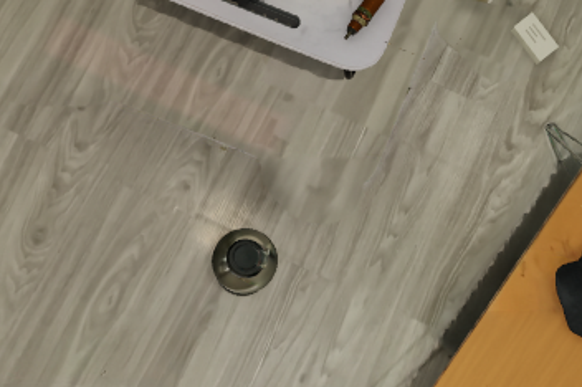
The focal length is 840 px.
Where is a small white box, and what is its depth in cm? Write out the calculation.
Position in the image: (538, 40)
Edge pixels: (520, 20), (548, 56)
Span in pixels = sqrt((548 - 520)^2 + (56 - 20)^2) = 46 px
Physical span ≈ 9.0 cm
Distance = focal length * physical span / span in pixels = 840 * 9.0 / 46 = 164.3 cm
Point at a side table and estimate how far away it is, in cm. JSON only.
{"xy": [524, 358], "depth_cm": 137.1}
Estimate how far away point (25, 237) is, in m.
1.596
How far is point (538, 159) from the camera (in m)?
1.661
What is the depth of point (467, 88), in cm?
167.4
